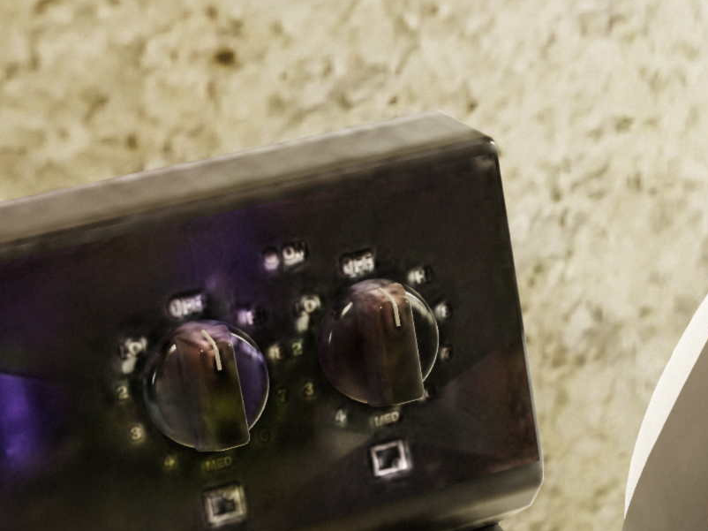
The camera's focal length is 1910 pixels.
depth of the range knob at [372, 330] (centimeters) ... 75.7
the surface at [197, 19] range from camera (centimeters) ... 81.1
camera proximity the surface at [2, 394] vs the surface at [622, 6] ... surface at [2, 394]
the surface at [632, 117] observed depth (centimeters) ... 91.5
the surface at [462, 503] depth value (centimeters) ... 81.0
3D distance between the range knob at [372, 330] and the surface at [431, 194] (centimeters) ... 6.5
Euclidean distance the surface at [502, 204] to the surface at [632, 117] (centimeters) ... 14.7
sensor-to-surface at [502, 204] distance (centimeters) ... 79.4
